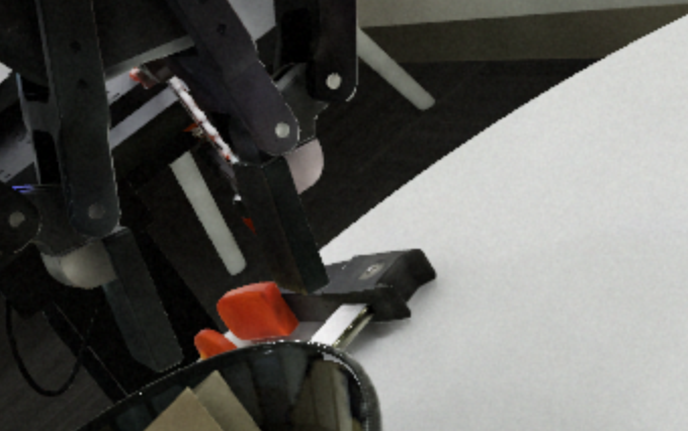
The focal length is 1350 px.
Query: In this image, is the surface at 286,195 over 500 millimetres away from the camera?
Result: No.
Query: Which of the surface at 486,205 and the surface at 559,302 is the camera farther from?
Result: The surface at 486,205.
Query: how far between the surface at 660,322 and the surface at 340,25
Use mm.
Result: Around 151 millimetres.
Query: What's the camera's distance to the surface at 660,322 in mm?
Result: Around 424 millimetres.
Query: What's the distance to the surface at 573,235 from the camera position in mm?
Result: Around 507 millimetres.
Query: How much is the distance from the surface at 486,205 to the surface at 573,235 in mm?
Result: Around 76 millimetres.
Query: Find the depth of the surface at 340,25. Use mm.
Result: Around 347 millimetres.
